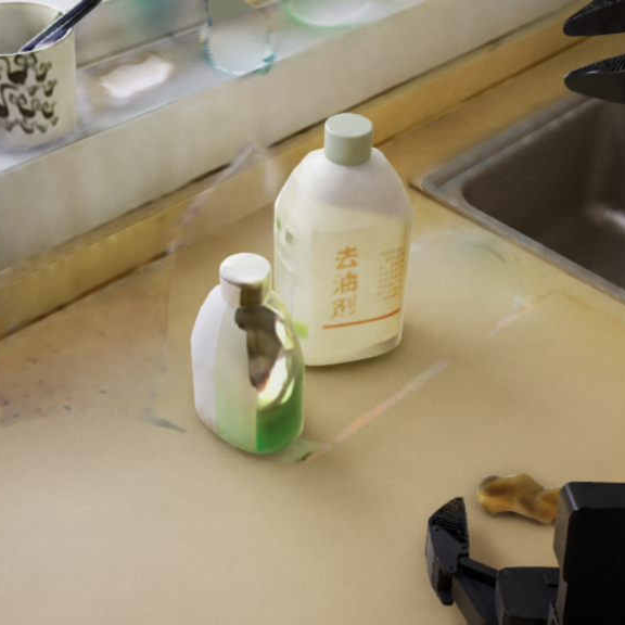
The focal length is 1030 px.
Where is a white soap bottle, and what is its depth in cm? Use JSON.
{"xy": [239, 357], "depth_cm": 72.6}
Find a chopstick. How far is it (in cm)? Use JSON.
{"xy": [81, 13], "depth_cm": 78.6}
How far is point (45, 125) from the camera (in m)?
0.822
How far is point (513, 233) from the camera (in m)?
1.026
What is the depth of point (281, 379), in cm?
73.7
